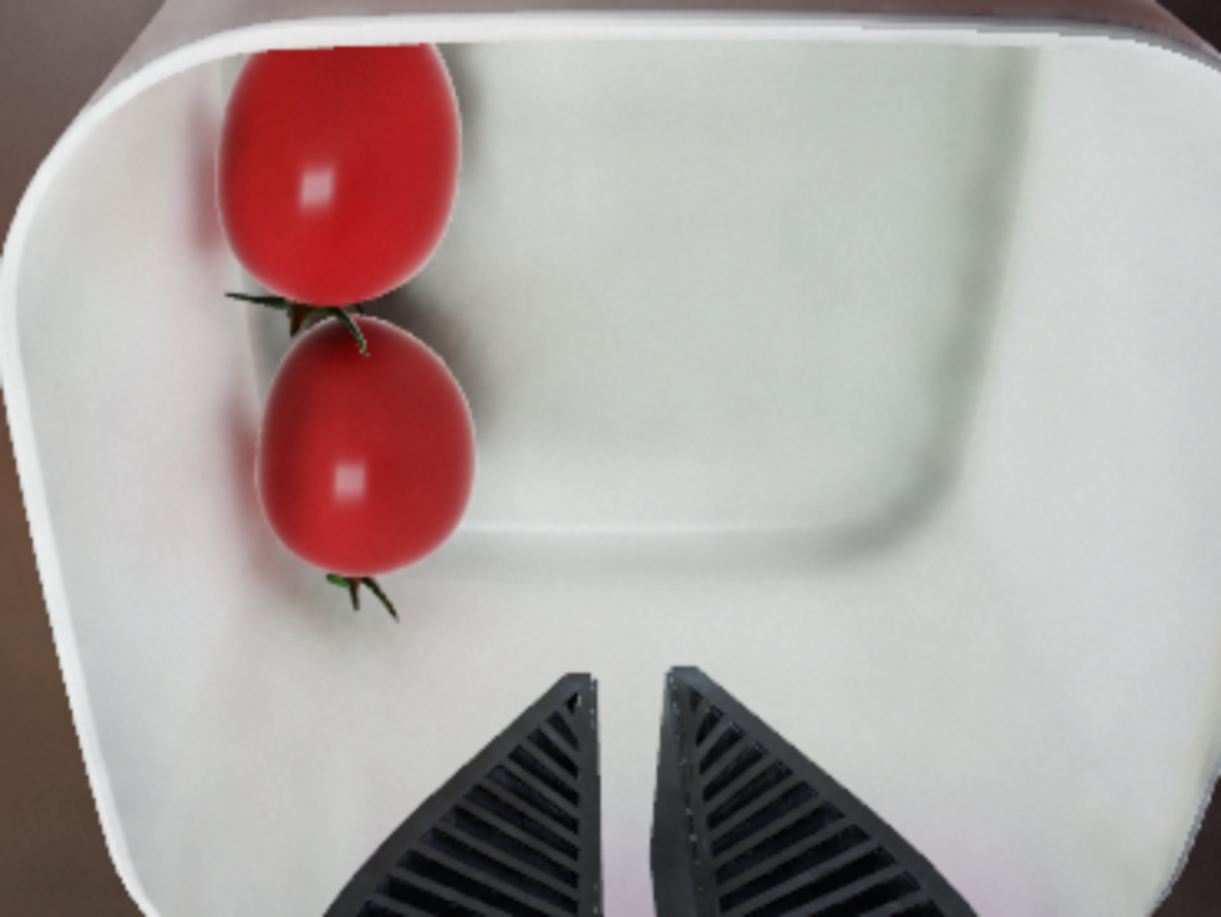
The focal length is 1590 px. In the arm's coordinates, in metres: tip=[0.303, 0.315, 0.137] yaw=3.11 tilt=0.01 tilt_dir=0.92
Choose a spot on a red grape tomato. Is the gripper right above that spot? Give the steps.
Red grape tomato: pixel (295, 156)
Spot straight below the gripper: (604, 401)
Gap right in the image: about -0.037 m
Gap up in the image: about 0.046 m
Image right, in the arm's axes = (cos(yaw), sin(yaw)) = (cos(3.11), sin(3.11)) = (-1.000, 0.032)
Image up, in the arm's axes = (-sin(yaw), cos(yaw)) = (-0.032, -1.000)
Move = gap right * image right + gap up * image up = -0.037 * (-1.000, 0.032) + 0.046 * (-0.032, -1.000) = (0.036, -0.047) m
Target = tip + move = (0.303, 0.315) + (0.036, -0.047) = (0.339, 0.268) m
Length of the move = sqrt(0.036^2 + (-0.047)^2) = 0.059 m
Lined up (within 0.02 m)? 0.059 >= 0.02, so no
